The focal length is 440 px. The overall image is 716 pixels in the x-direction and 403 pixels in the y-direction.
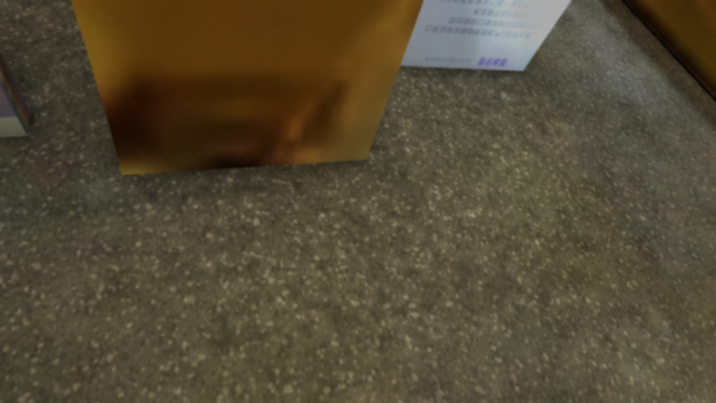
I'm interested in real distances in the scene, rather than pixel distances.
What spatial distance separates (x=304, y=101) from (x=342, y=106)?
0.044 meters

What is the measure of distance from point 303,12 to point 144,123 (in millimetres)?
188

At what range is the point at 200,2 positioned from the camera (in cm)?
34.3

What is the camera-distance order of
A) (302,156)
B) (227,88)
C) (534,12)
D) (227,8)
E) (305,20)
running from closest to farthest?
1. (227,8)
2. (305,20)
3. (227,88)
4. (302,156)
5. (534,12)

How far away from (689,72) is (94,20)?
106.2 centimetres

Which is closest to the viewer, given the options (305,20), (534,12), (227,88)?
(305,20)

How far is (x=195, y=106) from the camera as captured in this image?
42.4 centimetres

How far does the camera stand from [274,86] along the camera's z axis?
0.429m

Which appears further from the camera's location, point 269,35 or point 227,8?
point 269,35

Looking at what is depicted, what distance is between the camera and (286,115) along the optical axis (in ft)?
1.526

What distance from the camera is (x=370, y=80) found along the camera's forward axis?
45.7 centimetres

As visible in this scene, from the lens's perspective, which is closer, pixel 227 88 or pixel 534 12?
pixel 227 88

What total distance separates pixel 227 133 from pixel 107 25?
5.97 inches

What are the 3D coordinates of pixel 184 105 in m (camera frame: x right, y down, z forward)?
(-0.166, -0.091, 0.419)

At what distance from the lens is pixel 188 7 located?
343mm

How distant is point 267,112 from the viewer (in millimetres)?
454

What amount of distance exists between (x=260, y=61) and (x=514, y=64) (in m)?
0.506

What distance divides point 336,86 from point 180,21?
15.7 centimetres

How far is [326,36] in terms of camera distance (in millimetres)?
399

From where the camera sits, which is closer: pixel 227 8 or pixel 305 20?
pixel 227 8

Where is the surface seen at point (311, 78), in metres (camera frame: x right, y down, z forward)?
(-0.046, -0.121, 0.433)

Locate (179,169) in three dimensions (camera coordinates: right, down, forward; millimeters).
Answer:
(-199, -36, 490)

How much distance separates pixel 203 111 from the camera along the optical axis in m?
0.431
